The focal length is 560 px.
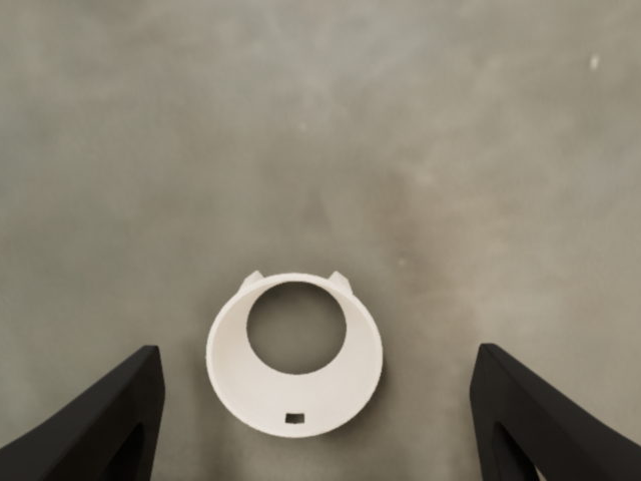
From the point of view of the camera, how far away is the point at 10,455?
0.232 feet

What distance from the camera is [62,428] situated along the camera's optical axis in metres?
0.078

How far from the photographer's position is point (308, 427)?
12.8cm

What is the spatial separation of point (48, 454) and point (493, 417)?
0.073 meters

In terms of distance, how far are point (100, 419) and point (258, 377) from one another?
0.059 meters

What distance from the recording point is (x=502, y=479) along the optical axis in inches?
3.85

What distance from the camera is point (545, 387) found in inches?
3.53

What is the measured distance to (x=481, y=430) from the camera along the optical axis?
108mm

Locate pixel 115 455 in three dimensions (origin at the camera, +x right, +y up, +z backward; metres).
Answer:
(-0.037, -0.039, -0.101)

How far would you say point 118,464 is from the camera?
0.327 ft

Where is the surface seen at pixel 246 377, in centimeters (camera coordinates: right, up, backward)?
(-1.8, -3.3, -13.5)

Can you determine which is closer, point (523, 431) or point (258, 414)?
point (523, 431)

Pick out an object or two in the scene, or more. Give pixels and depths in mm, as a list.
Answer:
- white plastic ring [352,383]: 132 mm

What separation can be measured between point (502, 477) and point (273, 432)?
51 millimetres

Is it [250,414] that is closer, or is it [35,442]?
[35,442]

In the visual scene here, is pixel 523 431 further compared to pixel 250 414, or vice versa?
pixel 250 414

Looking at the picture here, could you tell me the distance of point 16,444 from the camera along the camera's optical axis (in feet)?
0.240

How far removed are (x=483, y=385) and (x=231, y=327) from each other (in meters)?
0.058
